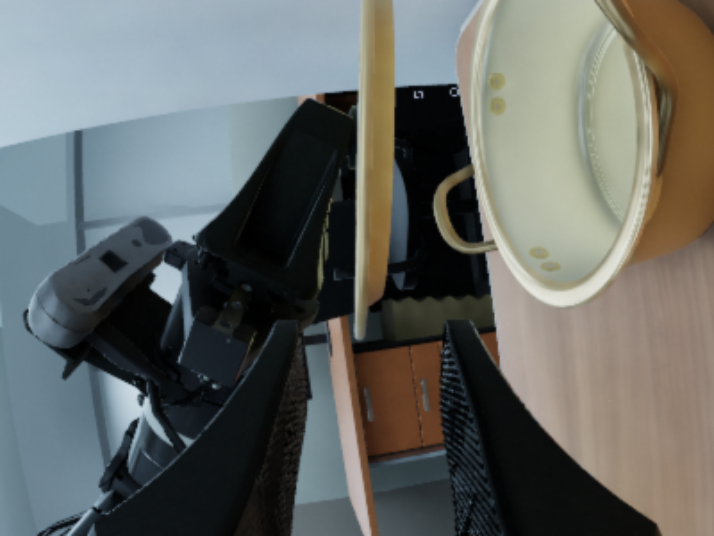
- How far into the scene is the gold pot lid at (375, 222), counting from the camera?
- 17.2 cm.
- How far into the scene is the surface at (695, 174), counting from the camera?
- 17.6 cm.
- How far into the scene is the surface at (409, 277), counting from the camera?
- 205.2 cm.
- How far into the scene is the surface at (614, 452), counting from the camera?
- 30.7 cm.
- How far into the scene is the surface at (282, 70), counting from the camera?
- 53.3 cm.
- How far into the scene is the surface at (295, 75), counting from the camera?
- 55.1 cm.
